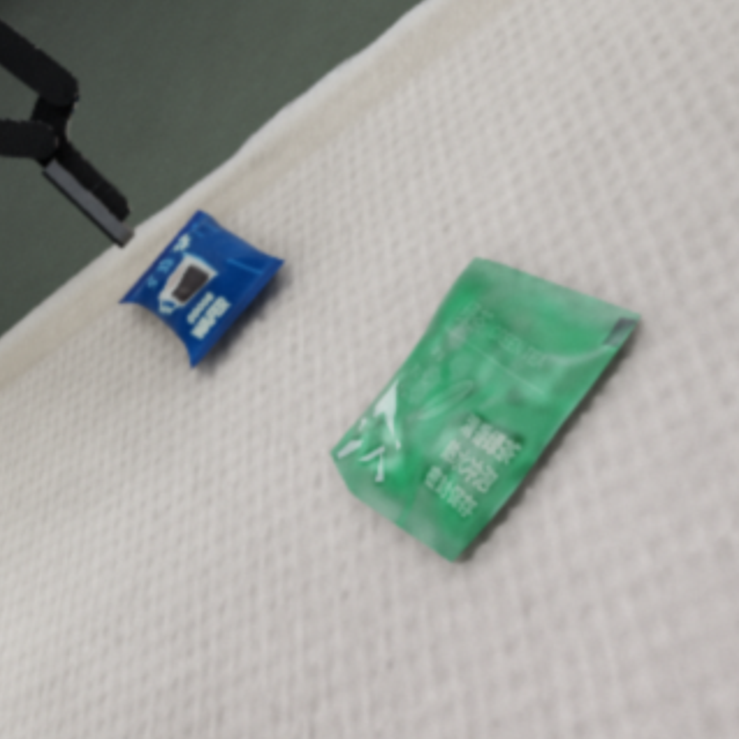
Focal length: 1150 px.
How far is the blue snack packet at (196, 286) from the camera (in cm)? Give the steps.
Physical span ≈ 5.4 cm
Edge pixels: (165, 324), (240, 236)
Apparent span = sqrt((240 - 165)^2 + (324 - 236)^2) = 116 px
Distance = focal length * physical span / apparent span = 1150 * 5.4 / 116 = 53.5 cm
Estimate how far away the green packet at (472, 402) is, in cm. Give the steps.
Physical span ≈ 9.4 cm
Edge pixels: (388, 518), (558, 285)
Apparent span = sqrt((558 - 388)^2 + (518 - 285)^2) = 288 px
Distance = focal length * physical span / apparent span = 1150 * 9.4 / 288 = 37.5 cm
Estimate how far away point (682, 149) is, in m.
0.38
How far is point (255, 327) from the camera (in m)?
0.51
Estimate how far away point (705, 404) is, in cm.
31.7
